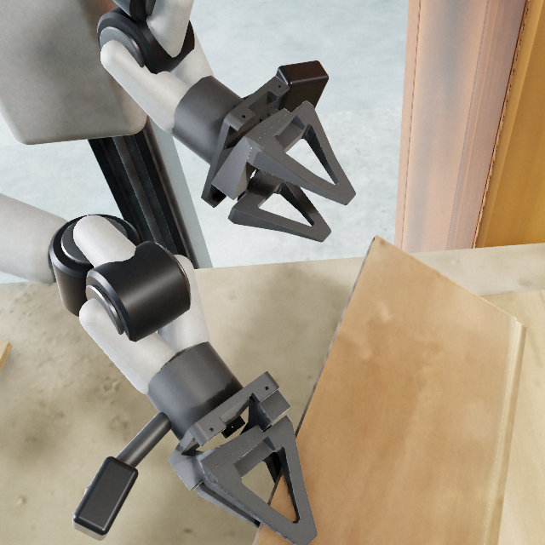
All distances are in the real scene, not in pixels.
Next, the distance between the point at [424, 194] and the point at [107, 165].
about 528 millimetres

From the point at [339, 100], how far is the point at [174, 421]?
about 1931 millimetres

Which is closer to where the photo was taken from, the point at [63, 176] or the point at [424, 194]?
the point at [424, 194]

Report the depth value at the point at [485, 447].
about 465 millimetres

